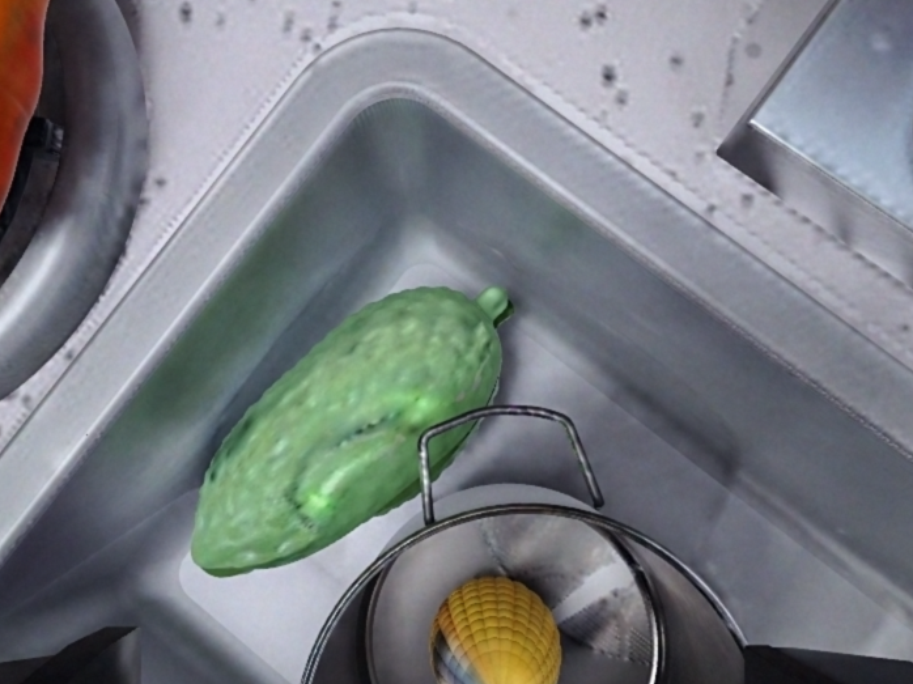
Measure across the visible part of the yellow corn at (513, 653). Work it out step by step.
Physical size ≈ 3.4 cm
Edge pixels: (430, 653), (560, 653)
Size in pixels = 560 - 430 = 130 px
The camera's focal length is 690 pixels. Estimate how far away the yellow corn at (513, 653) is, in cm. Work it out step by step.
Distance from the camera = focal length × physical size / size in pixels = 690 × 3.4 / 130 = 18.0 cm
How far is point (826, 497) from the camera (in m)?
0.185
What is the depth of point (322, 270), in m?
0.188
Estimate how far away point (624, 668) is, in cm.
19.9
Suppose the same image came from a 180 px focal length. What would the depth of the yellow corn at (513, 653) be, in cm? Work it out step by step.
Distance from the camera = focal length × physical size / size in pixels = 180 × 3.4 / 130 = 4.7 cm
